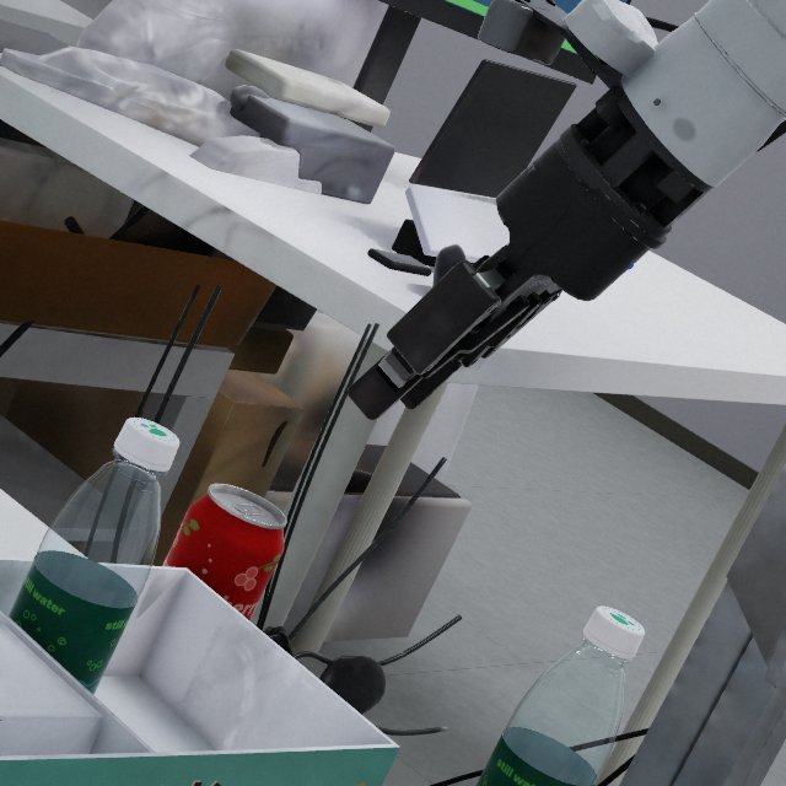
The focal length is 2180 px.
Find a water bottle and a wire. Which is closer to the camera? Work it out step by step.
Water bottle: pixel (89, 532), depth ≈ 115.2 cm
Wire: pixel (159, 416), depth ≈ 180.4 cm
Depths: 115.2 < 180.4
Closer to the camera: water bottle
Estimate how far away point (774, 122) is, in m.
1.088
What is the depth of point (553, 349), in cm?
184.1
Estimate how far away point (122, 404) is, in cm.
282.8
